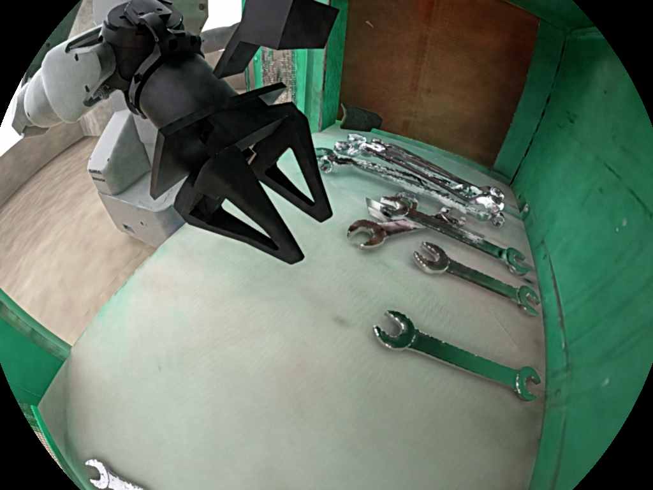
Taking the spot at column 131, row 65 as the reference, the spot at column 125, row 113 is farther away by 42.2 cm.
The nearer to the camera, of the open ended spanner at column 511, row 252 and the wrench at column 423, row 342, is the wrench.
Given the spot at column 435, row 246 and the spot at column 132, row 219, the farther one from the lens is the spot at column 132, row 219.
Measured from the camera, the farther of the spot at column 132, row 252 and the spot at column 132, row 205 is the spot at column 132, row 252.
